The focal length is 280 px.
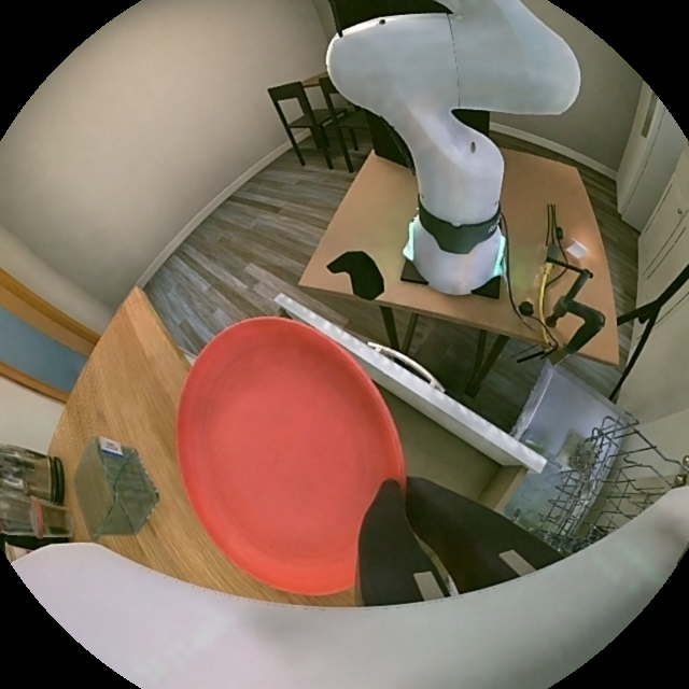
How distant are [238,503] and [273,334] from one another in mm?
145

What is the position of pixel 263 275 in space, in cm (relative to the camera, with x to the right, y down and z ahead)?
(-52.1, -44.5, 167.6)

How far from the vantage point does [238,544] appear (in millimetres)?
173

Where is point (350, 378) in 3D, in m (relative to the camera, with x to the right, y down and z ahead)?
(0.003, 0.020, 0.158)

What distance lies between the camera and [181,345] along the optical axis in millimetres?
1636

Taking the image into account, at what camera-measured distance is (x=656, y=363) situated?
576 mm

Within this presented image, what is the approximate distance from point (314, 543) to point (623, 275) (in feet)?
6.594

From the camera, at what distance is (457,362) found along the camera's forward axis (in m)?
1.139

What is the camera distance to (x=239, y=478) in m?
0.194

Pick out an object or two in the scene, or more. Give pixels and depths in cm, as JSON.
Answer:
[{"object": "clear plastic container", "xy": [130, 492], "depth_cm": 21.8}, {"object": "red plate", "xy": [283, 512], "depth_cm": 17.3}]

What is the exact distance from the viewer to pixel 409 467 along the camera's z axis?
380mm

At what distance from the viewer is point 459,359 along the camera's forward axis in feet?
3.746

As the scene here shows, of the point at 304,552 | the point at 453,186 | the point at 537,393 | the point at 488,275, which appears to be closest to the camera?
the point at 304,552

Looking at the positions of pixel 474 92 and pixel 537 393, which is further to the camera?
pixel 537 393

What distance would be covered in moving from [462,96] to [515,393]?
1.140 m

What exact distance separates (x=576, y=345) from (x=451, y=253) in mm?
234

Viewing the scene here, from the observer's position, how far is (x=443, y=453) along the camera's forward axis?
14.78 inches

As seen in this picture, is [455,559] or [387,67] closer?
[455,559]
